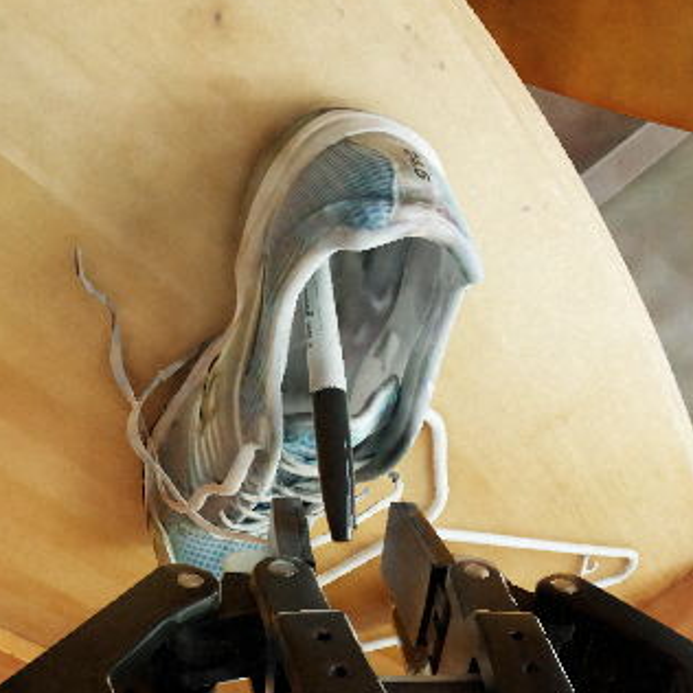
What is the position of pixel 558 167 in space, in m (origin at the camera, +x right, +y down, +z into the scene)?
(0.108, -0.093, 0.324)

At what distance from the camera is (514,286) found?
0.349m

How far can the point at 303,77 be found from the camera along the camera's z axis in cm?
27.0

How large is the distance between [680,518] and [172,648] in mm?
516

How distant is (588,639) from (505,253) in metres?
0.240

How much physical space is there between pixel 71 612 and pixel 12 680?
373mm

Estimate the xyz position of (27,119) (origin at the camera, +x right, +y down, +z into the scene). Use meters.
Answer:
(-0.126, -0.100, 0.246)

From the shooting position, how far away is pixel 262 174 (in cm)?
27.2

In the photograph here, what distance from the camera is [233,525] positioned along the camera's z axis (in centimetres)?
28.4

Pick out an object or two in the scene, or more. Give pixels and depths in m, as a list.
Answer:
- marker (332, 360): 0.225 m
- white clothes hanger (512, 540): 0.453 m

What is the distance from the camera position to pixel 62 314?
0.293 m

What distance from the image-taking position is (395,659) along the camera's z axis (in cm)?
51.2

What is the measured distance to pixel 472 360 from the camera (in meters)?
0.368

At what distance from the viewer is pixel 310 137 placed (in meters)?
0.256

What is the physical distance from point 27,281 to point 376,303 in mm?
159
